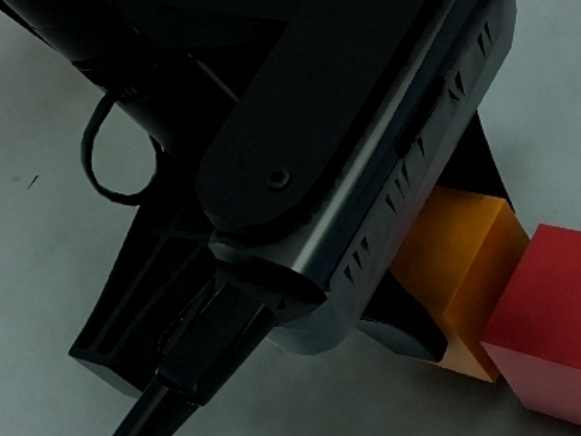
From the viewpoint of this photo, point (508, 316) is 301 mm away.
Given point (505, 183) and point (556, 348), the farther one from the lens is point (505, 183).
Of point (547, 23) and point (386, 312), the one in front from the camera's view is point (386, 312).
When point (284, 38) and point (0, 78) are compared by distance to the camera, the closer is point (284, 38).
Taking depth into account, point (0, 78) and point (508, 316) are 376 mm apart.
